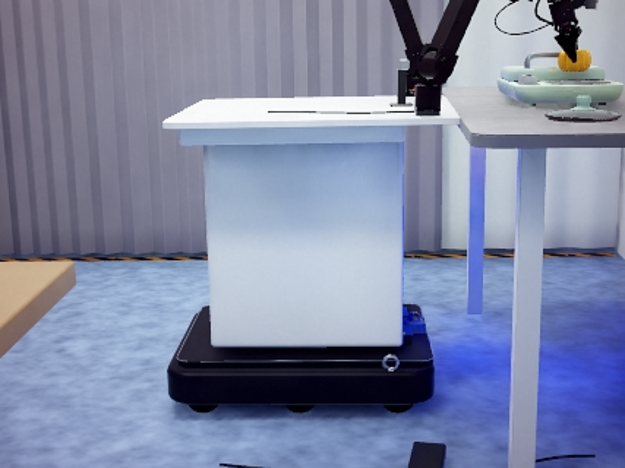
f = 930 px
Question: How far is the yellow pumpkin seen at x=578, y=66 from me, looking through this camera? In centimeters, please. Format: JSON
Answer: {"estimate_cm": 232}

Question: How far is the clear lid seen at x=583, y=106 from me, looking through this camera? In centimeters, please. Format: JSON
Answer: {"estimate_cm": 201}

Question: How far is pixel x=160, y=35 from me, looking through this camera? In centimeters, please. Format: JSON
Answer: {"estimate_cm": 377}

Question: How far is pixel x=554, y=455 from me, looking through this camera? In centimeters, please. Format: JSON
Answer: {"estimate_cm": 214}

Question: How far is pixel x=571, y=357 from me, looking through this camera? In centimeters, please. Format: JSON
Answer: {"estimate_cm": 276}

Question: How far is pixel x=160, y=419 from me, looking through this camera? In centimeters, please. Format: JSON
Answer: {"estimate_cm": 237}

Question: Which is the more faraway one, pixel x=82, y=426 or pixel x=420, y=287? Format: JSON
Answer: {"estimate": "pixel x=420, y=287"}

